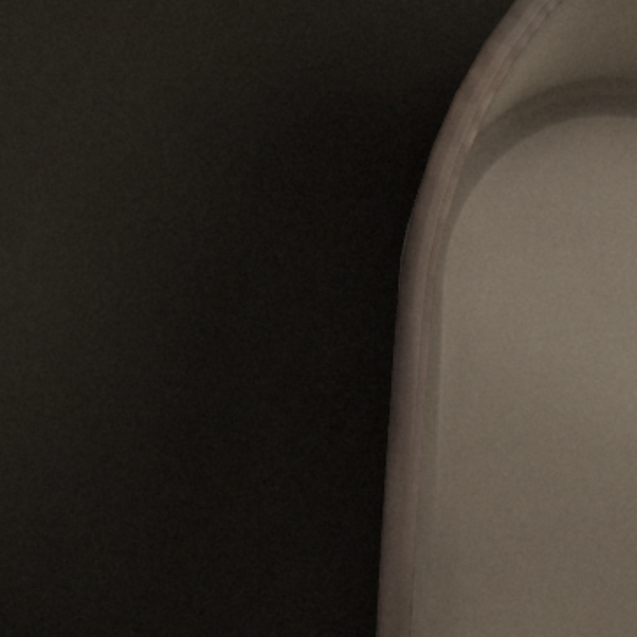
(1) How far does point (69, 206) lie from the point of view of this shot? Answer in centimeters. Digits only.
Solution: 18.2
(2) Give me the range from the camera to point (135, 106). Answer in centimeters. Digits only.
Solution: 18.1
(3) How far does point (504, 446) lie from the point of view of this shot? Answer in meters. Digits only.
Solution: 0.188
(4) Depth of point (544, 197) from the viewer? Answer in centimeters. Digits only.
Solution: 18.5
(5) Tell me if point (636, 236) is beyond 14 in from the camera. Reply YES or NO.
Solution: NO
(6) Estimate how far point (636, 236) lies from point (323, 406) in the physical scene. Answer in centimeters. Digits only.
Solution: 5.9
